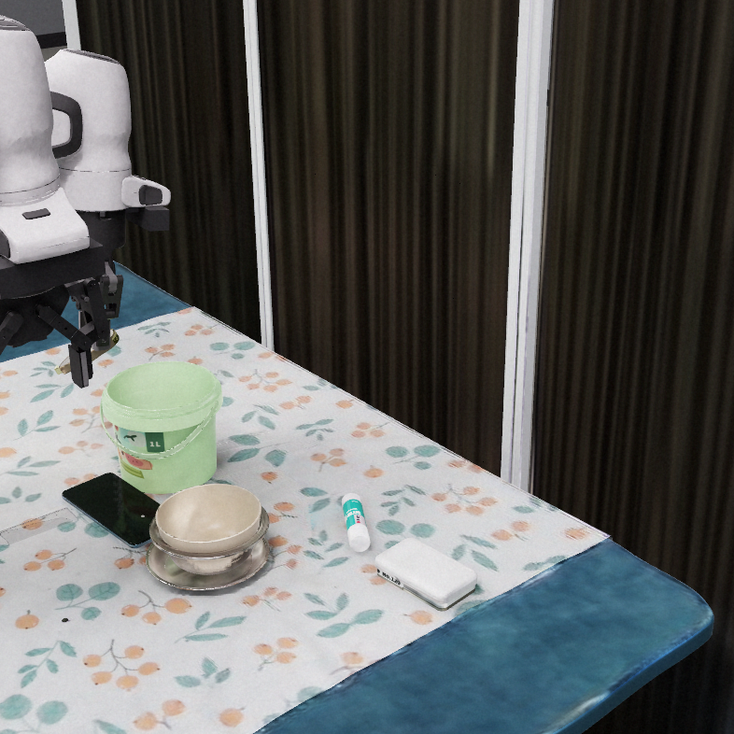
**Question:** what length is the white rectangular board eraser at pixel (x=429, y=579)
**Answer:** 0.4 ft

**Question:** What depth would a depth sensor at the camera report for the green plastic bucket at pixel (x=161, y=449)?
**Answer:** 4.9 ft

**Question:** Based on this photo, what's the distance between the beige bowl at pixel (x=200, y=516) and the clear plastic ruler at pixel (x=39, y=523)?
**Answer:** 0.7 ft

